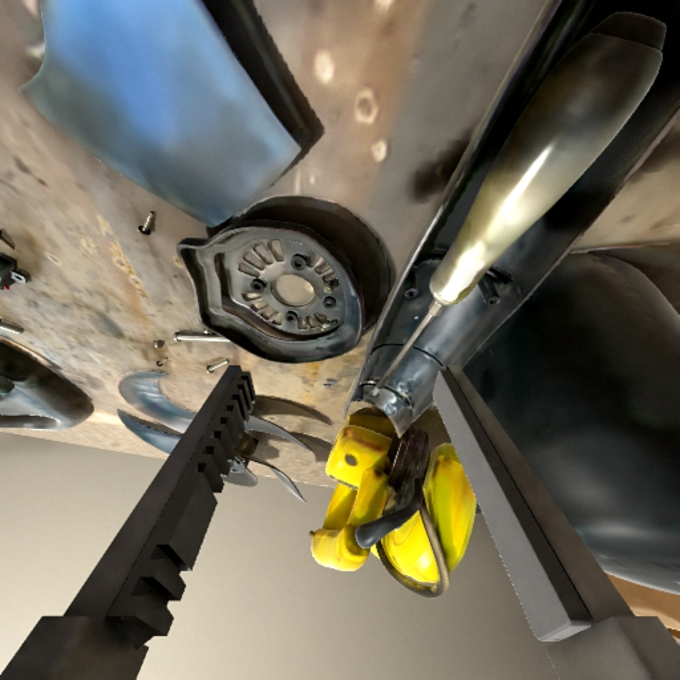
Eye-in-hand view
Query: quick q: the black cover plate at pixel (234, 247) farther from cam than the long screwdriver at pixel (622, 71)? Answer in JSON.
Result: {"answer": true}
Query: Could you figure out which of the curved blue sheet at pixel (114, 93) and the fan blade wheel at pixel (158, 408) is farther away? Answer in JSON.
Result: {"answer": "fan blade wheel"}
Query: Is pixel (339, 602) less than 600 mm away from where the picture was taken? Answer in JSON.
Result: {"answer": false}
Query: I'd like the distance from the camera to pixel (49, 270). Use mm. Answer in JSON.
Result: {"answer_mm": 198}
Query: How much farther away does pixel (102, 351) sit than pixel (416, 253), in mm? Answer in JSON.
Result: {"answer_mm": 163}
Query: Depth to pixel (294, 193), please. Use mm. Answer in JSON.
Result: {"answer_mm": 137}
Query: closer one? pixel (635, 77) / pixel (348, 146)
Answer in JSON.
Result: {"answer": "pixel (635, 77)"}
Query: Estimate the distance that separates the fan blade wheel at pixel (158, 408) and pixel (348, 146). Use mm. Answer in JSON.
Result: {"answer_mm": 439}
